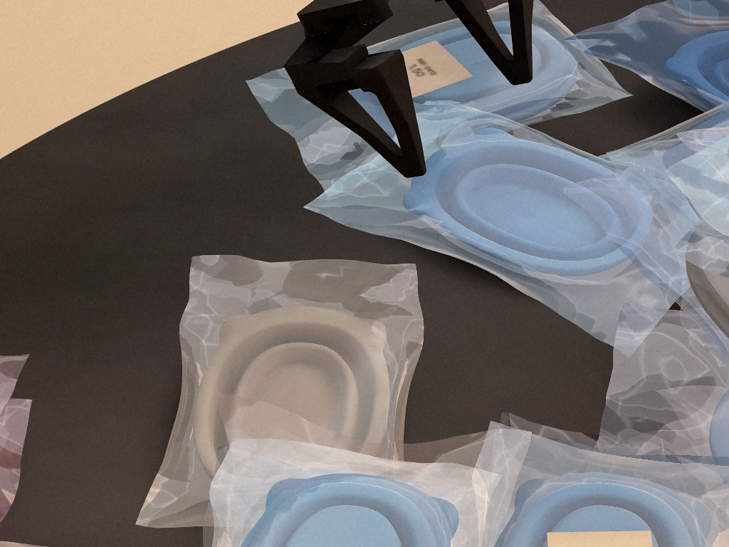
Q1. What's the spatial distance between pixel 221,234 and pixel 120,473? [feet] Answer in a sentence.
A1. A straight line from pixel 221,234 to pixel 120,473 would be 0.6 feet long.

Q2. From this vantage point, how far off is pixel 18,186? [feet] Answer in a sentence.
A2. From the viewpoint of this photo, pixel 18,186 is 4.2 feet away.

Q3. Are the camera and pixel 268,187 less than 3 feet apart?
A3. no

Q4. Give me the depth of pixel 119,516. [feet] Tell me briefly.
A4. The camera is separated from pixel 119,516 by 3.5 feet.

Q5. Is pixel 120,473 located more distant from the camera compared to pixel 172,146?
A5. no

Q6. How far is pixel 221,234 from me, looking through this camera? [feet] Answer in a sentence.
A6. From where the picture was taken, pixel 221,234 is about 4.0 feet away.

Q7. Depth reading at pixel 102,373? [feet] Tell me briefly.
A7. The camera's distance to pixel 102,373 comes out to 3.8 feet.

